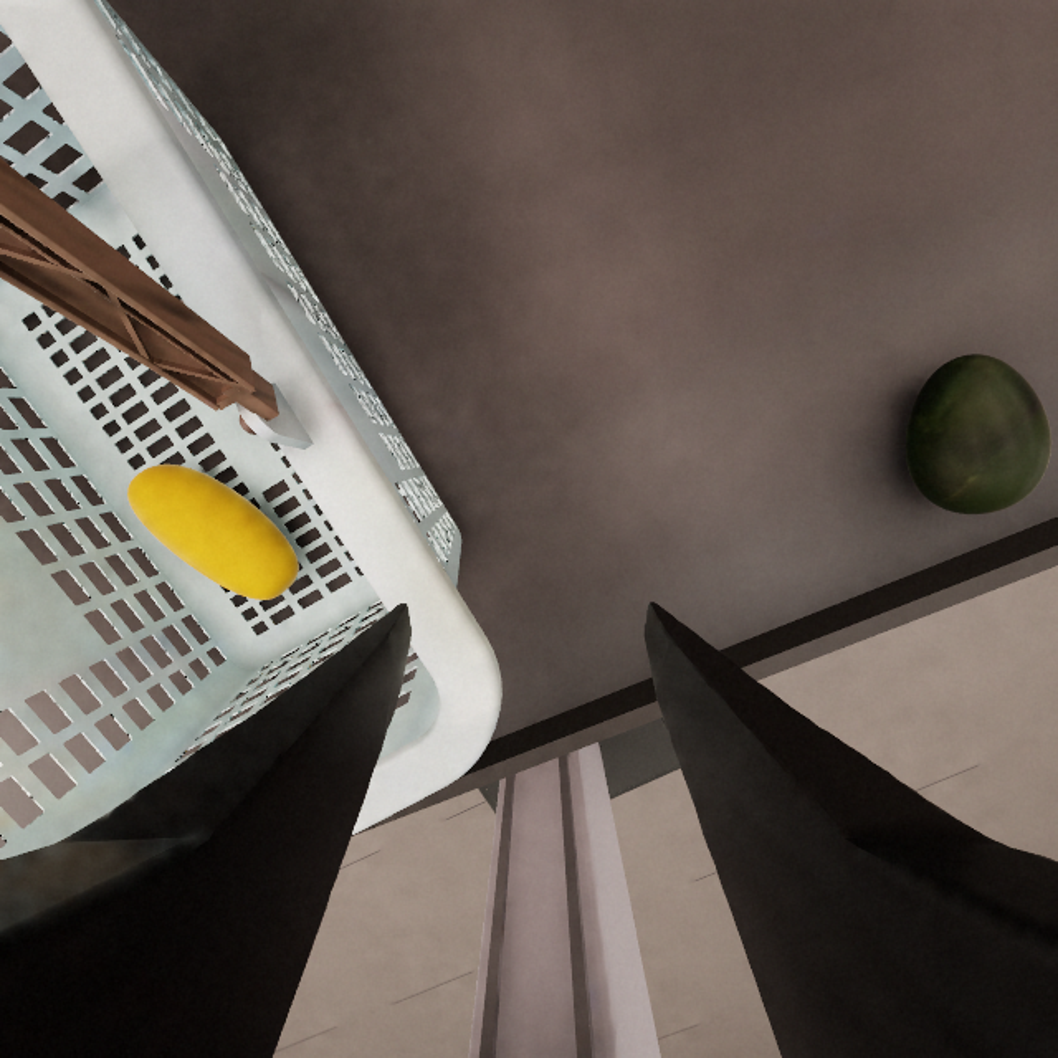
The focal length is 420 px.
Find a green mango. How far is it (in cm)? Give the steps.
Position in the image: (997, 445)
Edges: (978, 353), (978, 514)
Apparent size = 514 - 353 = 161 px
Physical size ≈ 9.9 cm
Distance from the camera = focal length · physical size / apparent size = 420 · 9.9 / 161 = 25.8 cm
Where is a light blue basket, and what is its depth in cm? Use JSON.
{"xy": [159, 185], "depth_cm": 11.0}
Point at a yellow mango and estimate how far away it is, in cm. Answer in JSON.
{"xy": [253, 557], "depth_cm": 28.0}
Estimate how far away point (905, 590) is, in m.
0.31
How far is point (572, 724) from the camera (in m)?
0.34
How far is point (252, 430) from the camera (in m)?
0.11
